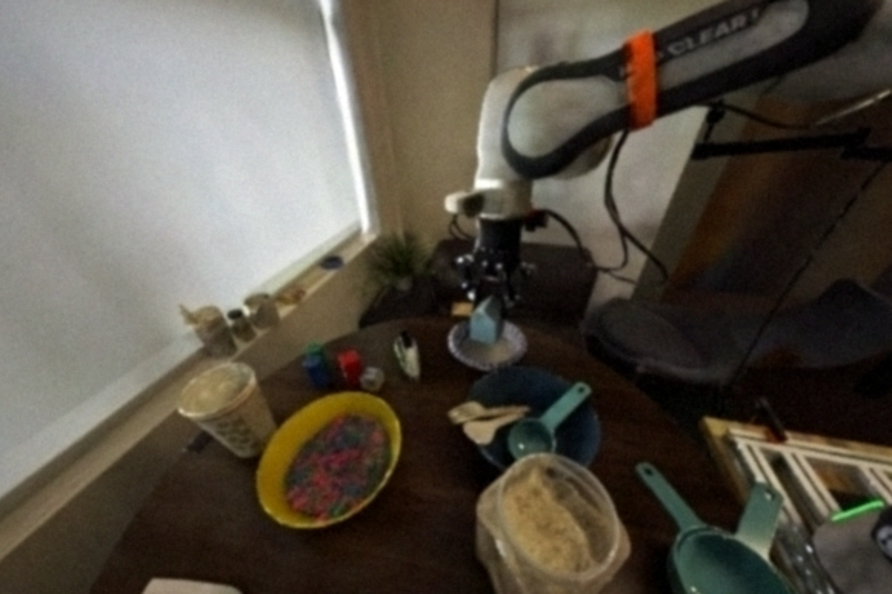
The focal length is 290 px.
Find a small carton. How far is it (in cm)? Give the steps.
Position in the image: (491, 331)
Opposite edges: (488, 298), (488, 342)
Span in pixels = 342 - 298 = 44 px
True span ~ 8.2 cm
Depth = focal length * true span / span in pixels = 290 * 8.2 / 44 = 54.0 cm
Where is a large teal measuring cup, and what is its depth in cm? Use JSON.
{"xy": [683, 514], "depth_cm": 30.0}
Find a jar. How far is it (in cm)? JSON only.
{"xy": [555, 559], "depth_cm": 22.0}
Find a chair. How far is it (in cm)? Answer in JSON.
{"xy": [714, 337], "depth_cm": 151.5}
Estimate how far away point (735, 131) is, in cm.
128.0
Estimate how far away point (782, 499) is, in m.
0.29
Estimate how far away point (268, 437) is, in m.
0.44
